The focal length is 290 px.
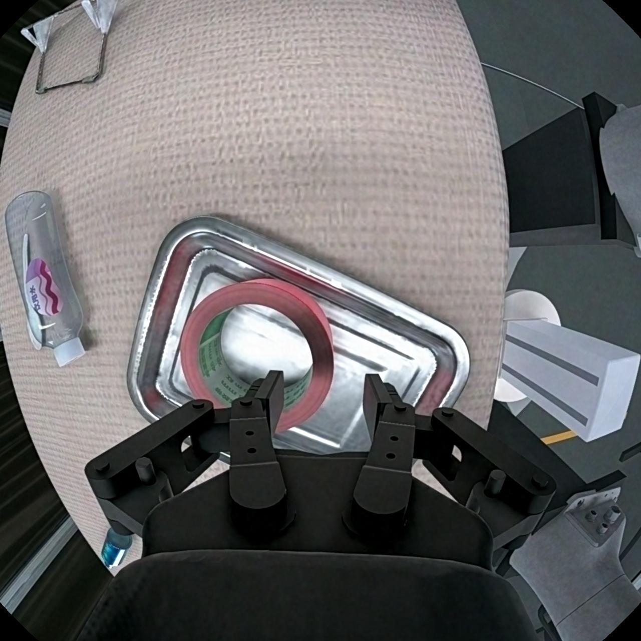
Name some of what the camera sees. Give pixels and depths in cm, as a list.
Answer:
- red tape (219, 378): 20.3 cm
- blue bottle (116, 548): 25.0 cm
- clear plastic bottle (38, 293): 17.1 cm
- metal wire rack (91, 79): 17.1 cm

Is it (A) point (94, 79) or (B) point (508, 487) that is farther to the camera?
(A) point (94, 79)

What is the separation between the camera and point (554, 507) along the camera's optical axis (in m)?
0.24

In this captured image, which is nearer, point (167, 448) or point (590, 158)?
point (167, 448)

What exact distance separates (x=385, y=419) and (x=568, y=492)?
0.42 metres

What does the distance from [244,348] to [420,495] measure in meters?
0.18

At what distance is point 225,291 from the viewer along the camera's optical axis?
0.557ft

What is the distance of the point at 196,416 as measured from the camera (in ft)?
0.32

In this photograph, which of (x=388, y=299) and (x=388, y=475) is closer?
(x=388, y=475)

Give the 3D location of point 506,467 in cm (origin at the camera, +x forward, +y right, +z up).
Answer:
(6.7, 5.4, -4.3)

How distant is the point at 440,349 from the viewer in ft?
0.70

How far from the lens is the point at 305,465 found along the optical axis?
0.08 metres

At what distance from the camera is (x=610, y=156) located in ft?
0.51

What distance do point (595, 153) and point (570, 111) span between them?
2.41 inches

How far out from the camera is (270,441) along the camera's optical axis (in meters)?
0.08

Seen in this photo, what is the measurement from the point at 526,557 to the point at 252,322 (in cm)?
46.0

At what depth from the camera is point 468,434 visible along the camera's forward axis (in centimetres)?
8.7

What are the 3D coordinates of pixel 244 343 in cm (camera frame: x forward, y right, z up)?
(22.5, -6.0, -1.8)
